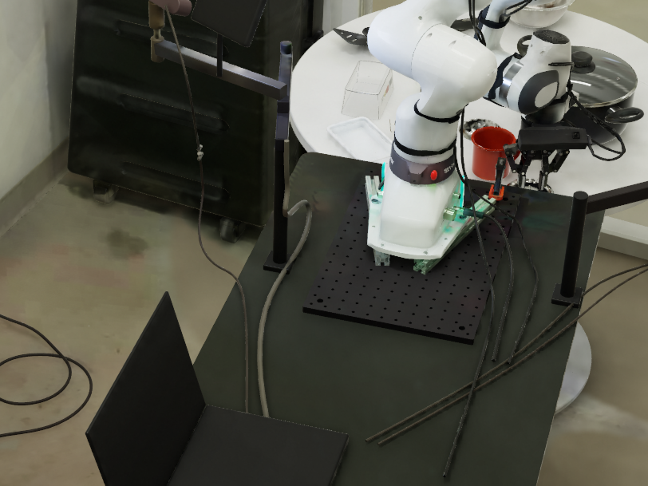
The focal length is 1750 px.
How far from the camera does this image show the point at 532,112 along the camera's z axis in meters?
3.352

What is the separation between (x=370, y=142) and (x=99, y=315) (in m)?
1.026

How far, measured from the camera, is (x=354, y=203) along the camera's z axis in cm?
332.2

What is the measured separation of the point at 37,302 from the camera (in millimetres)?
4435

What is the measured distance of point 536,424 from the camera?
112.45 inches

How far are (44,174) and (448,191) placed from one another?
1918mm

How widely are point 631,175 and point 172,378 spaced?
131.4cm

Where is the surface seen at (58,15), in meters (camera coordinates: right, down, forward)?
(-0.703, -0.603, 4.654)

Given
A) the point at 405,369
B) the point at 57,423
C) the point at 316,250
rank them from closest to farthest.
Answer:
the point at 405,369, the point at 316,250, the point at 57,423

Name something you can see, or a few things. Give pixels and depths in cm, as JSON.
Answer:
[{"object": "clear plastic container", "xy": [363, 86], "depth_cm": 378.5}]

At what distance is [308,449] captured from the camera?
2.765 metres

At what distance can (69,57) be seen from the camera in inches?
187.74

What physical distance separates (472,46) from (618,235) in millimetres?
1754

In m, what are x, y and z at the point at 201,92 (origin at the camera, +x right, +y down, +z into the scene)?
(-0.310, -0.381, 4.437)

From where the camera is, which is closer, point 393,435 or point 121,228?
point 393,435

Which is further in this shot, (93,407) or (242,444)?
(93,407)

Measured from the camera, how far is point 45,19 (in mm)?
4594

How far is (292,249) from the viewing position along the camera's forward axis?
3219mm
